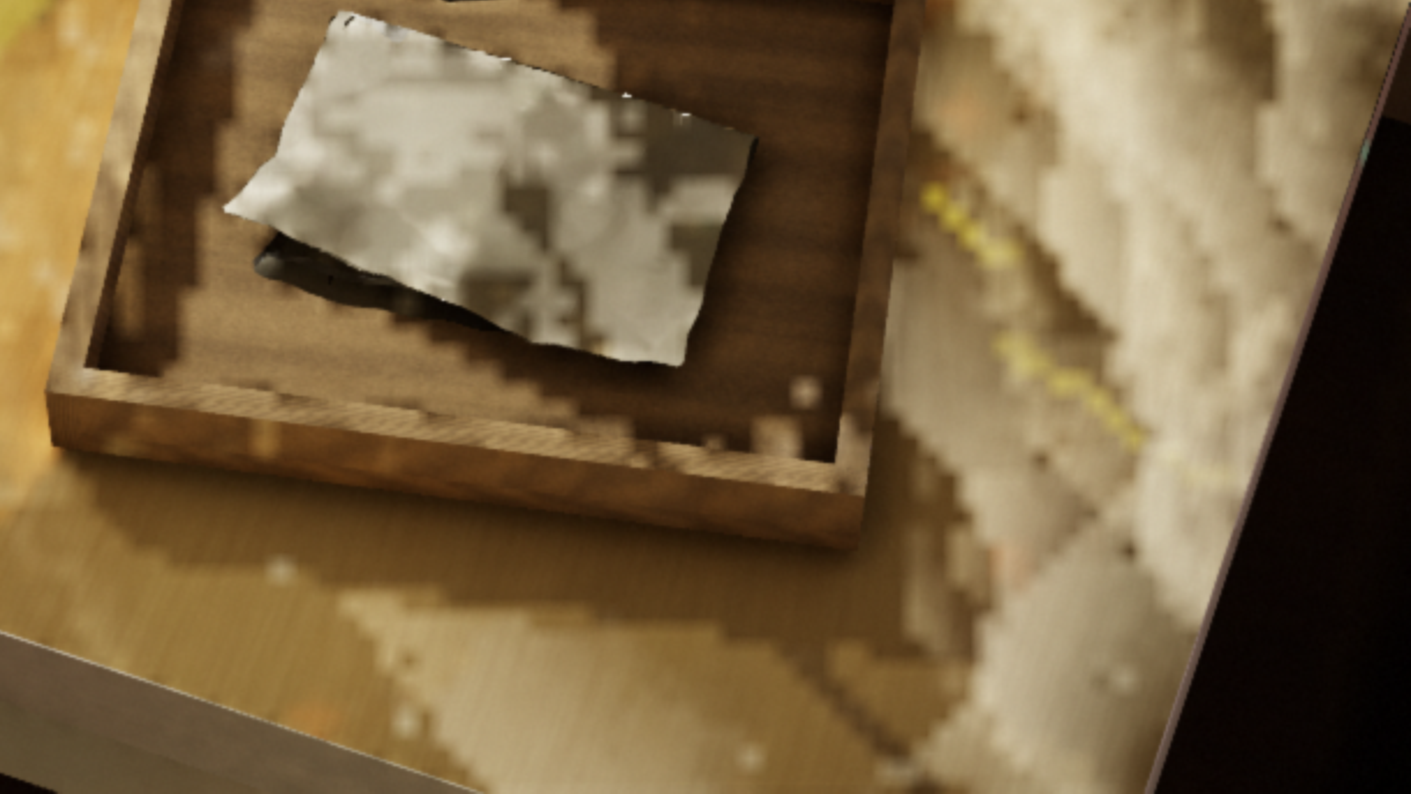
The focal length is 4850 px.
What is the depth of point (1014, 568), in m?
1.177
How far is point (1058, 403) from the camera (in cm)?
120.5
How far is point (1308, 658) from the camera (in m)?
2.015
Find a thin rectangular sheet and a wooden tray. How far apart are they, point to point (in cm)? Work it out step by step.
Thin rectangular sheet: pixel (549, 197), depth ~ 121.1 cm
Wooden tray: pixel (535, 454), depth ~ 116.6 cm
Offset across the image ~ 6.1 cm
Depth offset = 121.1 - 116.6 = 4.5 cm
Total distance = sqrt(offset across the image**2 + depth offset**2) = sqrt(6.1**2 + 4.5**2) = 7.6 cm
